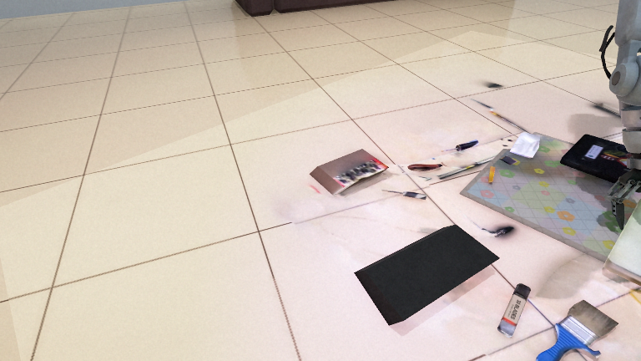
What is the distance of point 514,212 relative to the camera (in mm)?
824

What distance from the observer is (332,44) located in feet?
6.271

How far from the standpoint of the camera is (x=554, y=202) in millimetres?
847

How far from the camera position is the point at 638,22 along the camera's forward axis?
0.661 meters

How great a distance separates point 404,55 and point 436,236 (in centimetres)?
123.0

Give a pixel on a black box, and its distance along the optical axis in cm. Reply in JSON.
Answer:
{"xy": [390, 289], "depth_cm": 63.0}

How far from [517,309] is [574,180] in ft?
1.531

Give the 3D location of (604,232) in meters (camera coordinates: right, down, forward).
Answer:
(0.598, 0.110, 0.765)

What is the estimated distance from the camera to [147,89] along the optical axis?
1.500 m

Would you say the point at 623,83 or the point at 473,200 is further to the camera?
the point at 473,200

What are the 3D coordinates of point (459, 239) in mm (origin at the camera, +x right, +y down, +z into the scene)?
(277, 117, 725)

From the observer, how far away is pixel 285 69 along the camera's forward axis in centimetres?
163.4

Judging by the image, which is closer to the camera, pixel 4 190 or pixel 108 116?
pixel 4 190

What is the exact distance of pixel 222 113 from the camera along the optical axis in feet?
4.264

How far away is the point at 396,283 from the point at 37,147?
118.2cm

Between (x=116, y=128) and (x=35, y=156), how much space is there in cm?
24.0

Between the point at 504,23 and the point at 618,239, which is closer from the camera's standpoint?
the point at 618,239

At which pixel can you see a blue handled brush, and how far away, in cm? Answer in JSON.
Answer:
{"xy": [582, 318], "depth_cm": 60.3}

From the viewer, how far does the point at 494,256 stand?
0.677 meters
